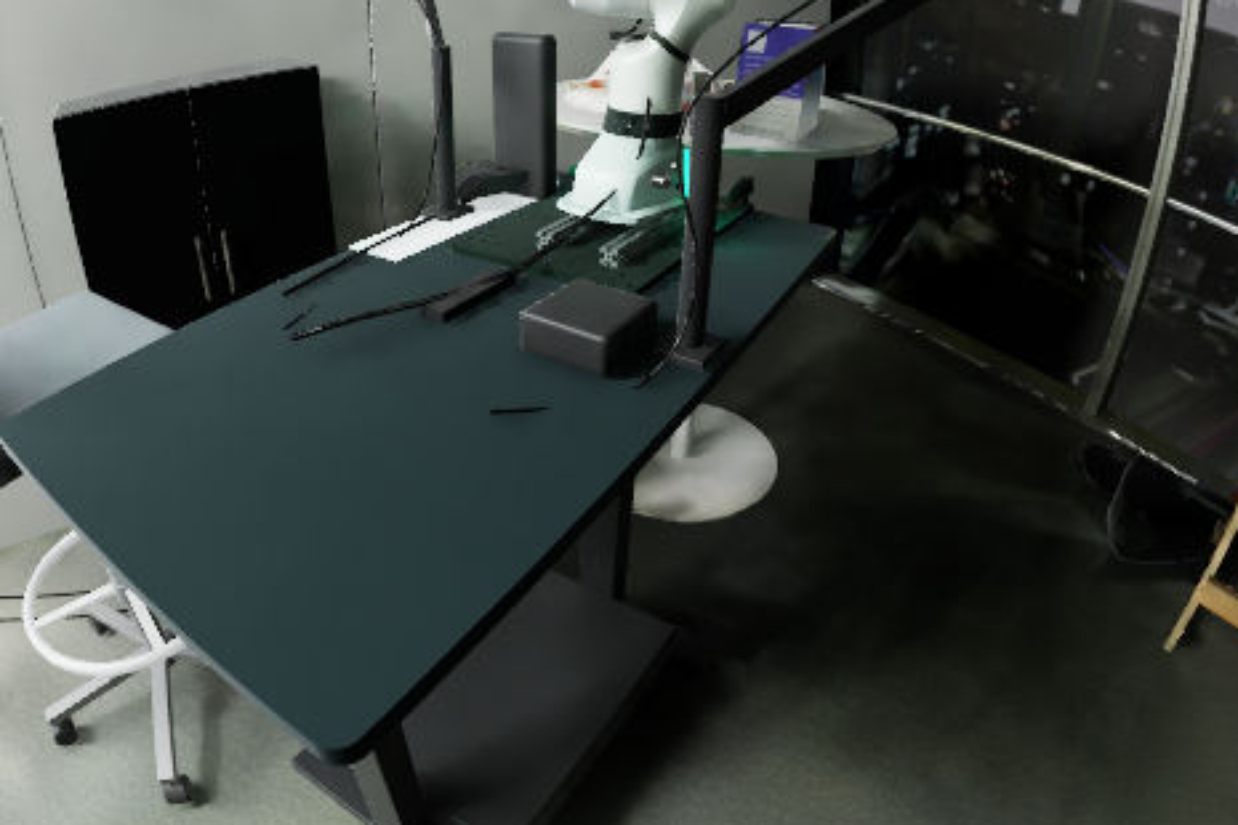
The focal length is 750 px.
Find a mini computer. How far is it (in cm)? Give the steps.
Pixel: (608, 315)
Edge pixels: (531, 306), (646, 344)
Size in the image = sqrt((646 - 531)**2 + (344 - 306)**2) = 121 px
Physical size ~ 13.1 cm
Distance from the camera = focal length * physical size / size in the image = 750 * 13.1 / 121 = 81.2 cm
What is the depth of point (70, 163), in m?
1.281
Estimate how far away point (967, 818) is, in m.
1.168
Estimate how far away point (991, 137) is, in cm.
249.3
